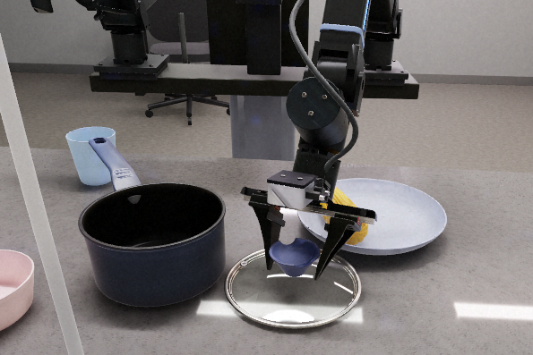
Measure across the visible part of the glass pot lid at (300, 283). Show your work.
True span ~ 17.1 cm
Edges: (224, 283), (361, 283)
Span in the image = 361 - 224 = 137 px
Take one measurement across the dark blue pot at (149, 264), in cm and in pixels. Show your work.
True span ~ 17.1 cm
Edges: (79, 216), (224, 234)
Span in the image = sqrt((224 - 79)**2 + (234 - 216)**2) = 146 px
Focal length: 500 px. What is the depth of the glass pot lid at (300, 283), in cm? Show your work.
Depth = focal length * true span / span in the image = 500 * 17.1 / 137 = 62.4 cm
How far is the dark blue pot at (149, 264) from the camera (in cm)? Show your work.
Depth = focal length * true span / span in the image = 500 * 17.1 / 146 = 58.6 cm
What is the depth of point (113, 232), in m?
0.66
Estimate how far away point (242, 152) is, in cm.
132.9
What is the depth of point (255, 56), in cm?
103.4
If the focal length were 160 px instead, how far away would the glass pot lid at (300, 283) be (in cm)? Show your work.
Depth = focal length * true span / span in the image = 160 * 17.1 / 137 = 20.0 cm
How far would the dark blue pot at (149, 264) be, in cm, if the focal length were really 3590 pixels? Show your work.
Depth = focal length * true span / span in the image = 3590 * 17.1 / 146 = 420.5 cm
